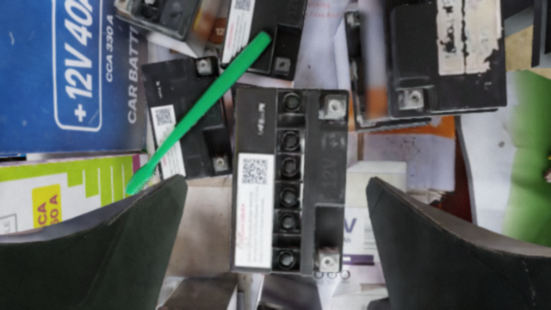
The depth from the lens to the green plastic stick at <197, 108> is 0.28 m.
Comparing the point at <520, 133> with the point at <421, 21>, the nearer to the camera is the point at <421, 21>.
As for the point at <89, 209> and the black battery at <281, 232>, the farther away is the point at <89, 209>.
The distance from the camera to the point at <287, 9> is 0.28 m.
